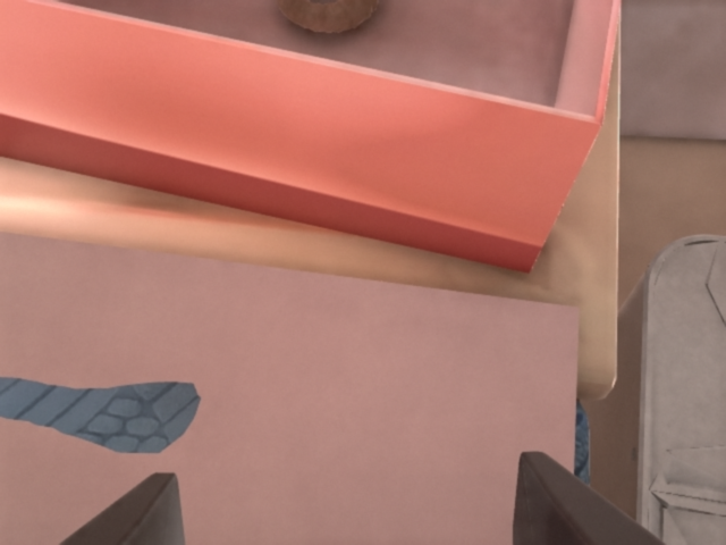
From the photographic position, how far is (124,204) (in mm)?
402

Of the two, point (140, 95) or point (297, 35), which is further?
point (297, 35)

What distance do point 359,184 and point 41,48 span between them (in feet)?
0.435

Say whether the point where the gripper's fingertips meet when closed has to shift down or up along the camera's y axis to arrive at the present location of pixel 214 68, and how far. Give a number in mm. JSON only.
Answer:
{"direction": "up", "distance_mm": 102}

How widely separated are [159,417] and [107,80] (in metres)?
0.137

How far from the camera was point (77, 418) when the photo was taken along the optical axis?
1.154 ft

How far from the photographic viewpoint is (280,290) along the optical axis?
37.9 cm

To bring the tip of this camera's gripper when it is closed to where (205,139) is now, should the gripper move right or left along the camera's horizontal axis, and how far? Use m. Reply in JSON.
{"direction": "left", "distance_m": 0.062}

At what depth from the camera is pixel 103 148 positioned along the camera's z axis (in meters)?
0.378

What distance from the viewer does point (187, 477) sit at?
1.121 ft

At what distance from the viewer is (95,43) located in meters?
0.310

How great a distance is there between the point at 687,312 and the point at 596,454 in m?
0.139

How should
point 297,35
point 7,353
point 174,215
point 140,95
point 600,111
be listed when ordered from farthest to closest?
point 297,35 > point 174,215 > point 7,353 > point 140,95 > point 600,111

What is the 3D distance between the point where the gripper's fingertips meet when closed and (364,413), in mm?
247

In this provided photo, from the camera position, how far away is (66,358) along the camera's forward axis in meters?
0.364

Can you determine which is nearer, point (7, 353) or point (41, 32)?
point (41, 32)

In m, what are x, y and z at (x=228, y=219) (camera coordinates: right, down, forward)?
(-0.063, -0.025, 0.399)

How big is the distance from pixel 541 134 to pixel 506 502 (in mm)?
146

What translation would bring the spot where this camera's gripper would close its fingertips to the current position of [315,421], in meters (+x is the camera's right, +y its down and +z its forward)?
(-0.018, 0.033, 0.244)

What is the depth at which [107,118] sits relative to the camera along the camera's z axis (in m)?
0.355

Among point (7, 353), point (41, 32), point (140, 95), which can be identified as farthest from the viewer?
point (7, 353)

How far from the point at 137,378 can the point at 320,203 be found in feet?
0.355

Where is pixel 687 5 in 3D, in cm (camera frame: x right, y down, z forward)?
(29.1, -23.9, 76.2)

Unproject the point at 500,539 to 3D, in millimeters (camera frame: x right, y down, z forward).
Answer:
(54, 104, 332)

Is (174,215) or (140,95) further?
(174,215)

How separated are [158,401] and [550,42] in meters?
0.267

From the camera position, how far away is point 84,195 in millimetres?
404
